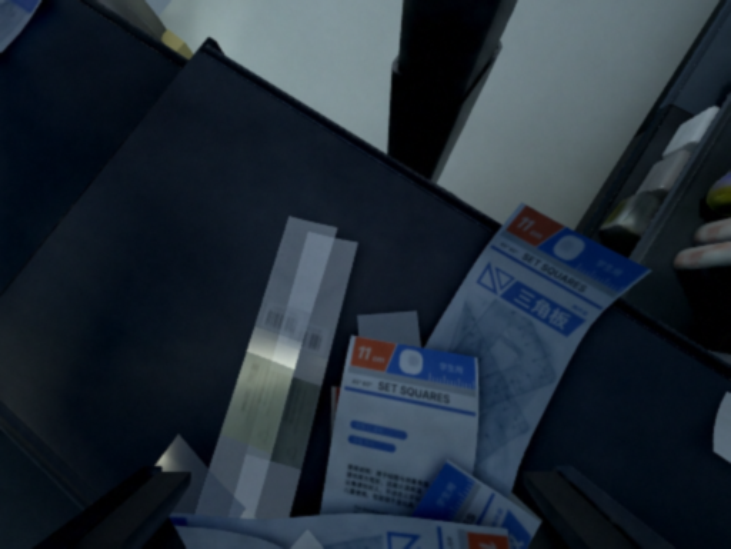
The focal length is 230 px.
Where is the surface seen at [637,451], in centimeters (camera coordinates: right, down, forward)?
(15.9, 10.3, 13.6)

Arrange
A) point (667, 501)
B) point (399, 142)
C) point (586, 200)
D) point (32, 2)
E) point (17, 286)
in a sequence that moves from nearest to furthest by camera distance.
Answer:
point (667, 501), point (17, 286), point (32, 2), point (399, 142), point (586, 200)

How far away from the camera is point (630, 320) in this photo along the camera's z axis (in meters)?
0.144

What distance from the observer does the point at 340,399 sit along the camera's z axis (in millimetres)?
132

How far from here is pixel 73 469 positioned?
0.156 meters

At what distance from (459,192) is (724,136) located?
82.8 centimetres

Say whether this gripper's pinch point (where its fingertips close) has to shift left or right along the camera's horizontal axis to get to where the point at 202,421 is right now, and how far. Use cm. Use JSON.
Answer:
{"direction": "left", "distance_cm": 10.6}

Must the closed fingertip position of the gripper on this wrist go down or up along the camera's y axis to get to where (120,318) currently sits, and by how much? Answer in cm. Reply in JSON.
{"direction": "up", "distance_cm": 2.5}

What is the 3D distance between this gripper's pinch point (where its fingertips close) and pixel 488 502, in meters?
0.103

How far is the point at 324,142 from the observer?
0.171 m

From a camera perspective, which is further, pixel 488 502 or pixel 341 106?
pixel 341 106

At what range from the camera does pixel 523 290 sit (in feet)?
0.480

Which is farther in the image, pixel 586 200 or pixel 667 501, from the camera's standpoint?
pixel 586 200

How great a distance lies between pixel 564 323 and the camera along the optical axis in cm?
14.2

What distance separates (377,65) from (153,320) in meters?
1.731

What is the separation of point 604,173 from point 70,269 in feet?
6.051

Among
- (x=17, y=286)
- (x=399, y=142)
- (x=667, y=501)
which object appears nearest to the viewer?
(x=667, y=501)

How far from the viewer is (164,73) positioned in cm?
19.7

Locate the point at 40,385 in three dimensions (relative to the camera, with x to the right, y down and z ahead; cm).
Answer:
(-22.9, 7.8, 16.4)

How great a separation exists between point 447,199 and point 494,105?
5.115 ft

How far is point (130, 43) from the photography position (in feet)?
0.662

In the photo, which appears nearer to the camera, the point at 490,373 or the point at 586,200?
the point at 490,373

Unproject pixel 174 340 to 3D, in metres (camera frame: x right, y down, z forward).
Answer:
(-0.132, 0.046, 0.161)

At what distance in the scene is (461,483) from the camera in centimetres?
11.8

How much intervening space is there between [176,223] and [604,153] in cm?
182.3

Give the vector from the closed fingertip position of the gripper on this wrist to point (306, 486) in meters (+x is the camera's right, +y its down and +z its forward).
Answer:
(-0.035, 0.077, 0.079)

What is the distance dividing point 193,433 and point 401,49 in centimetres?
59.2
